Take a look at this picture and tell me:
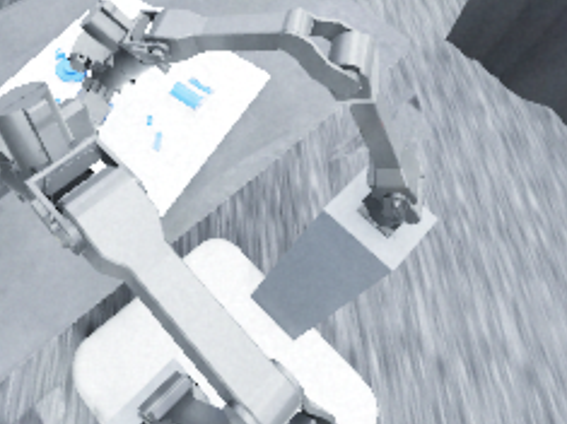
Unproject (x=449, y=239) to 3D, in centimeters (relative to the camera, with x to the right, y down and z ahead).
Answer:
(45.0, 5.2, 202.3)

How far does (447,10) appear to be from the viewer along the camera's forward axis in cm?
251.1

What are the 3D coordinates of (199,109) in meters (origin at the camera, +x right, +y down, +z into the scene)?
(-0.166, -0.190, 1.014)

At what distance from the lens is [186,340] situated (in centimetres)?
43.3

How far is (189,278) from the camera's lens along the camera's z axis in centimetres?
44.7

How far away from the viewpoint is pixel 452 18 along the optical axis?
2.498 meters

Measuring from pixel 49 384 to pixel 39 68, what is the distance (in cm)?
87.3

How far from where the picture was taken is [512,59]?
7.583 ft

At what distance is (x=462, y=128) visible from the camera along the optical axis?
7.358 ft

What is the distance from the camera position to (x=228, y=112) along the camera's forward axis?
105.6 centimetres

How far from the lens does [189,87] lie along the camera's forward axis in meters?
1.052

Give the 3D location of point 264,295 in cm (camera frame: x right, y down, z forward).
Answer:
(-7.9, 17.9, 142.2)

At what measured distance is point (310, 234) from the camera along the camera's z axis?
1123mm
